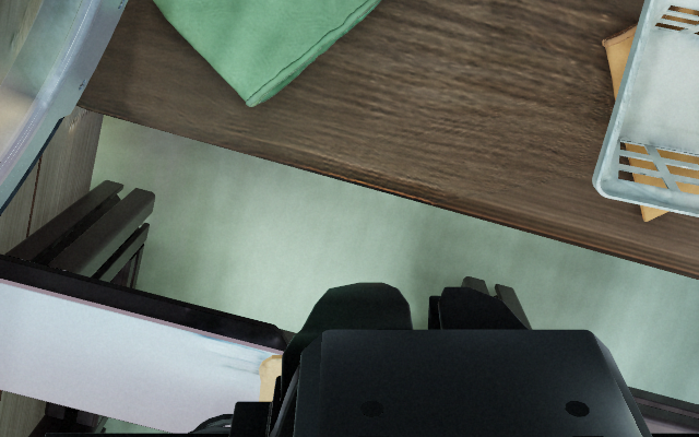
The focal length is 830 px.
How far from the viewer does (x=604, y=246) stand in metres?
0.470

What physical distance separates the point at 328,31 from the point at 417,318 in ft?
0.867

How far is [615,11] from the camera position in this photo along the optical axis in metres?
0.435

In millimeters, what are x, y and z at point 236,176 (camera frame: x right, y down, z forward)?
(-82, -30, 598)

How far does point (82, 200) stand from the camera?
54.6 centimetres

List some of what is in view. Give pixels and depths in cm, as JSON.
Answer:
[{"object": "white plastic basket", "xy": [653, 75], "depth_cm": 43.3}]

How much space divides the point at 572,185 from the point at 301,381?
413 millimetres

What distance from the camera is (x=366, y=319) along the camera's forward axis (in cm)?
11.9

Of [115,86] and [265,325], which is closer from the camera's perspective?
[265,325]

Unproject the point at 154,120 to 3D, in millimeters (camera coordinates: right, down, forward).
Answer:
(-108, -54, 457)

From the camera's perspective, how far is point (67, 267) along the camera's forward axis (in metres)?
0.441

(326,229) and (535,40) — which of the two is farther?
(326,229)

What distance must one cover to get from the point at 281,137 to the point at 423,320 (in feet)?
0.746

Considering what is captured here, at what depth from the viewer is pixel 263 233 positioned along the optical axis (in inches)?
24.00

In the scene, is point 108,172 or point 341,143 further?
point 108,172

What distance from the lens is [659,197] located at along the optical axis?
39.9 centimetres

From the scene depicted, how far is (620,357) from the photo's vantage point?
63.0cm

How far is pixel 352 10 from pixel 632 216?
0.194m
